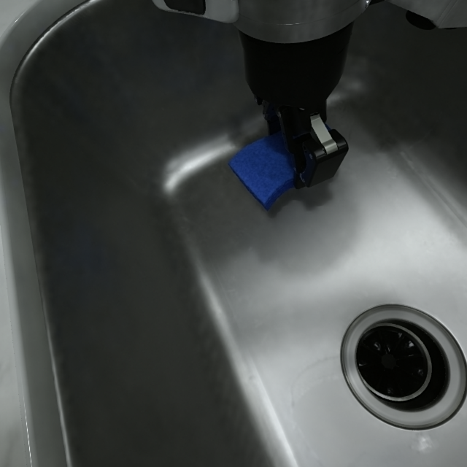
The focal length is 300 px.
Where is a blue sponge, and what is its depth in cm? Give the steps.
Pixel: (268, 160)
Endpoints: (251, 143), (288, 190)
Size in pixels = sqrt((288 - 251)**2 + (190 - 143)**2) = 60 px
True size ~ 6.7 cm
Depth = focal length * true size / size in pixels = 300 * 6.7 / 60 = 33.5 cm
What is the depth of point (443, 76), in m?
0.34
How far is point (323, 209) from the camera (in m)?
0.39
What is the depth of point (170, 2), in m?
0.19
